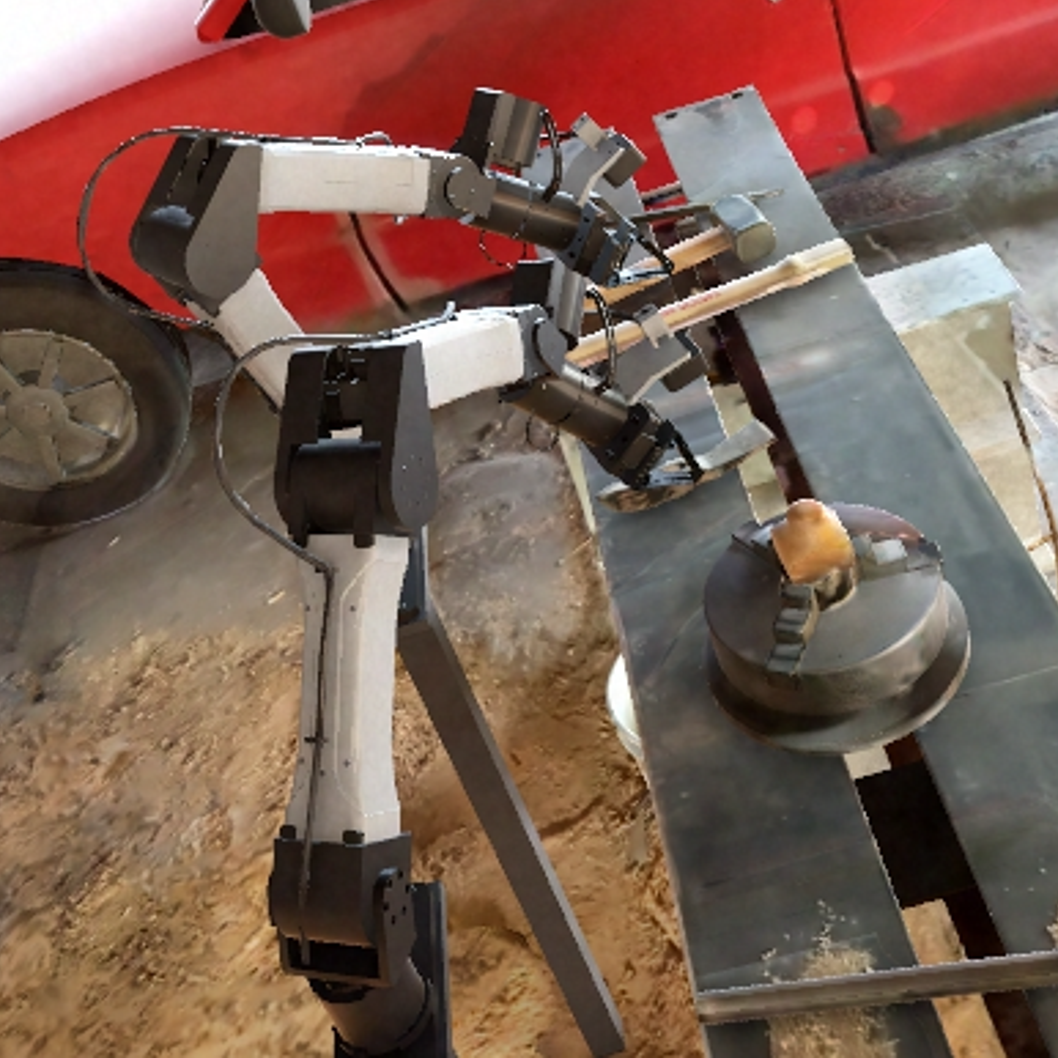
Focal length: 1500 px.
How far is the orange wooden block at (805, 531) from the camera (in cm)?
110.1
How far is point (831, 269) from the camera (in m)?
1.63
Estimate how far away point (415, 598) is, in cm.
135.7
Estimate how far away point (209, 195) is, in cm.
116.7
